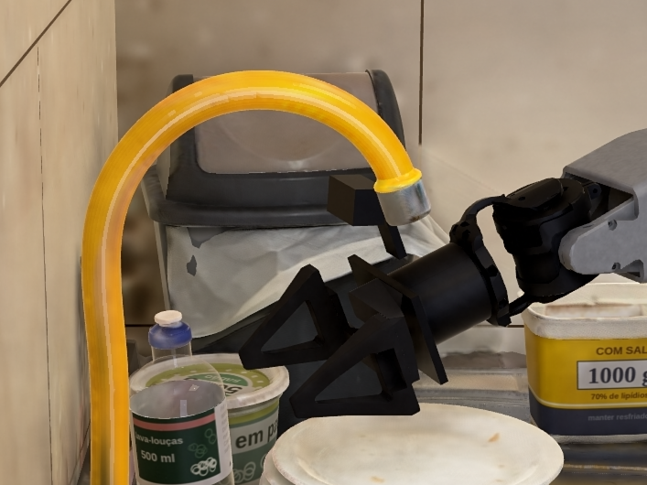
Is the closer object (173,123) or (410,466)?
(173,123)

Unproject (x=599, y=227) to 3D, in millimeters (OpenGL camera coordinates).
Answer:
(182, 10, -1308)

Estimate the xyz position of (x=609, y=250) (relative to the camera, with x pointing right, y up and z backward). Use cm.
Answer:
(18.9, -0.5, -131.5)

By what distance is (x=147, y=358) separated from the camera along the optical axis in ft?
6.166

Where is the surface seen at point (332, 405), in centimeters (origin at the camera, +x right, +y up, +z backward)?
(0.6, -10.3, -125.5)

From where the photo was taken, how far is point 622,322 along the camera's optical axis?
1.652m

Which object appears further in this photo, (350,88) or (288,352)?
(350,88)

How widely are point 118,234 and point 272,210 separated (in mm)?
634

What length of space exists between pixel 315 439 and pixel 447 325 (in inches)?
5.74

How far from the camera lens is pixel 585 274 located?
131.2 cm

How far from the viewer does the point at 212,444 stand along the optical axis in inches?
49.41

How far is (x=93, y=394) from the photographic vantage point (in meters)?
1.004

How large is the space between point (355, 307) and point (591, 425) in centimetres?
44.4

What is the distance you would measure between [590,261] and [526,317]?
388 mm

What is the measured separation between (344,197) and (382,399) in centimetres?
13.1

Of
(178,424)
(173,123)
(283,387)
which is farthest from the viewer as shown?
(283,387)

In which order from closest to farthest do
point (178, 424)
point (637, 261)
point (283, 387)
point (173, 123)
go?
point (173, 123) < point (178, 424) < point (637, 261) < point (283, 387)

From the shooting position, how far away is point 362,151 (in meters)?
1.008

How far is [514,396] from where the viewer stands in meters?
1.805

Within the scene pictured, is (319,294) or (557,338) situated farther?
(557,338)

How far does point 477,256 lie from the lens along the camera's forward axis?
1.306 metres

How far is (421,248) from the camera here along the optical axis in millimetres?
1661

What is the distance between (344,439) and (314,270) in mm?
135
